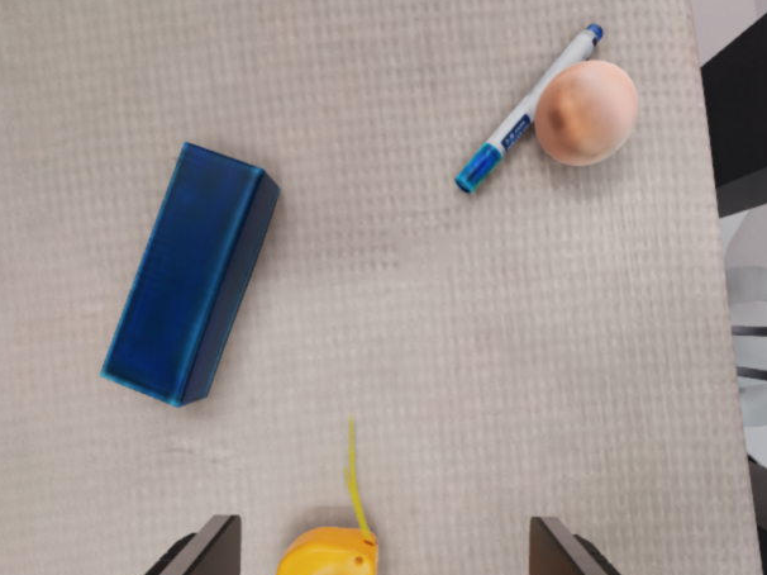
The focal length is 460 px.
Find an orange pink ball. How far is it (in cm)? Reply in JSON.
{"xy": [577, 112], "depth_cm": 26.9}
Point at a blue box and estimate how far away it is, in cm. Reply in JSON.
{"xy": [166, 327], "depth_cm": 28.0}
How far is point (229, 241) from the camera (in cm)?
28.0
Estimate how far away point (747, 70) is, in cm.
45.1
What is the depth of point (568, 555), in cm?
11.0
